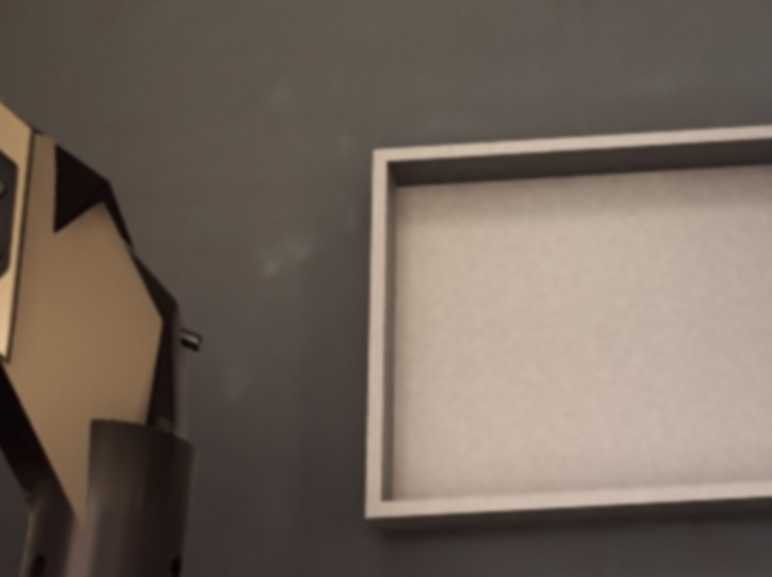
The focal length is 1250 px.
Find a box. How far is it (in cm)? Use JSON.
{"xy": [622, 354], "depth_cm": 70.5}
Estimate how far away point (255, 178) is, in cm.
76.8
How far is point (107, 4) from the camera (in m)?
0.827
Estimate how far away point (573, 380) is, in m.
0.700
